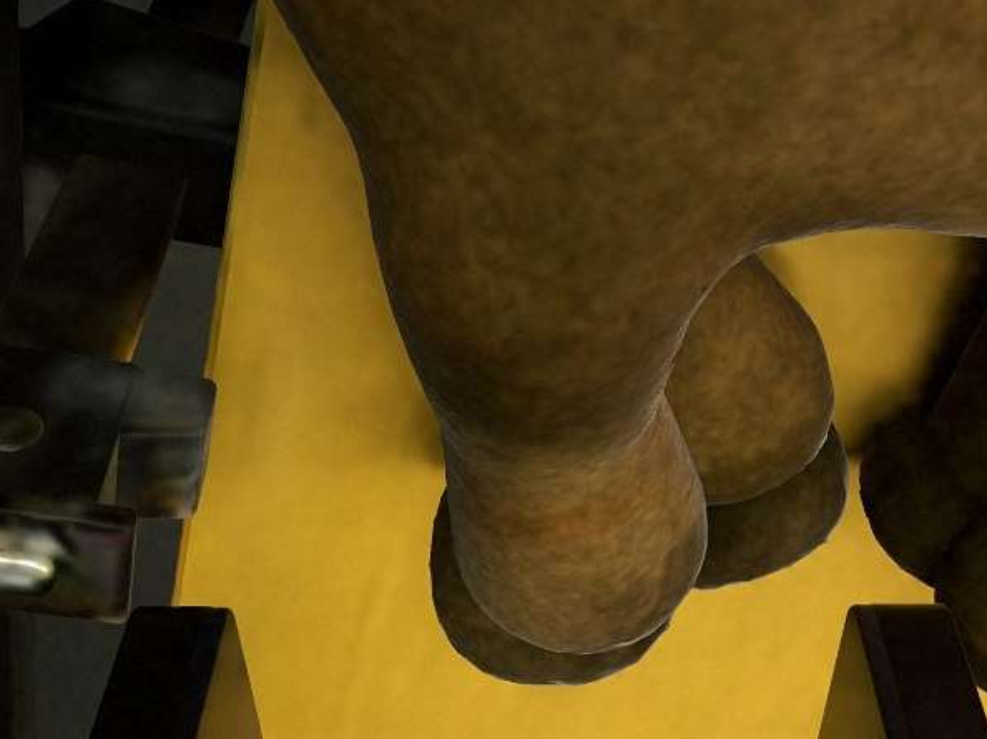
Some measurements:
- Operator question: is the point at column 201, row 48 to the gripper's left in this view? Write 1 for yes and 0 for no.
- 1
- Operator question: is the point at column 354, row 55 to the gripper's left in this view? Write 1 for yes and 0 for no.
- 1
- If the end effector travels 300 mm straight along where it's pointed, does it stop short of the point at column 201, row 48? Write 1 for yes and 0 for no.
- 0
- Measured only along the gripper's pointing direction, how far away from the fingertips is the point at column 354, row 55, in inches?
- 0.9 in.
